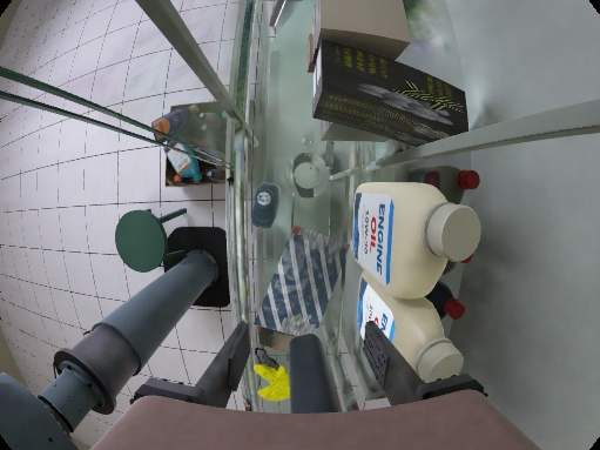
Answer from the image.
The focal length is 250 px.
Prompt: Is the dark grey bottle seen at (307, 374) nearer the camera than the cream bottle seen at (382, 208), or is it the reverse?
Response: The cream bottle.

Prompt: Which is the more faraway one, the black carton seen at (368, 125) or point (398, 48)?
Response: The black carton seen at (368, 125).

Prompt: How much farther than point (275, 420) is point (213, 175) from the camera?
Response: Around 37.6 inches.

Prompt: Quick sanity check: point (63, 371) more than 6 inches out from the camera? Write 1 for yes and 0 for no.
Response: 1

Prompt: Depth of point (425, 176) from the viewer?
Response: Around 22.0 inches.

